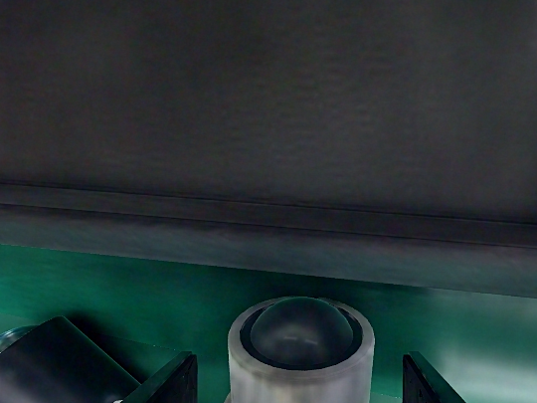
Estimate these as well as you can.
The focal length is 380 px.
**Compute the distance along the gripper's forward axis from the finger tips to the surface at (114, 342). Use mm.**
52 millimeters.

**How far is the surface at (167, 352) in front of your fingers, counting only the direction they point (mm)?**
49 millimeters.

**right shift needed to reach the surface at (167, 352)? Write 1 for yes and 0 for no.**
0

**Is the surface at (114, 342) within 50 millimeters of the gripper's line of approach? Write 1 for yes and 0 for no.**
0

